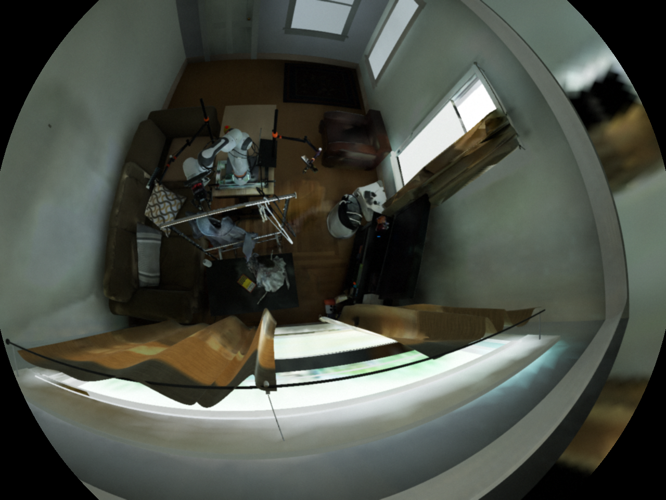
Ranking the laundry basket seen at (347, 222) and the grey striped cushion seen at (151, 277) by depth, the farther comes out as the laundry basket.
The distance from the camera to the cloth seen at (268, 277) is 2.19 metres.
Measured from the camera, the clothes rack seen at (221, 250) is 2.55 metres away.
